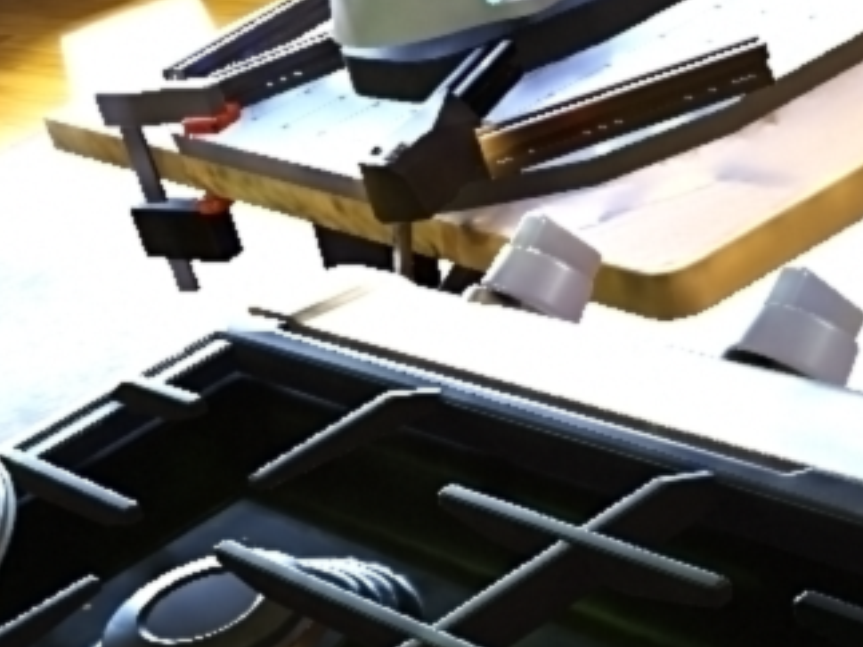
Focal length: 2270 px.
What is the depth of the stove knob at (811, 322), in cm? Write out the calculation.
Actual size: about 3.6 cm
Edge pixels: (756, 302), (854, 339)
Size in pixels = sqrt((854 - 756)^2 + (339 - 302)^2) = 105 px
Distance from the camera = focal length * actual size / size in pixels = 2270 * 3.6 / 105 = 77.8 cm
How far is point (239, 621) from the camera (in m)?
0.755
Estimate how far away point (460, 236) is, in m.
1.172
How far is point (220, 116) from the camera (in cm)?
138.0
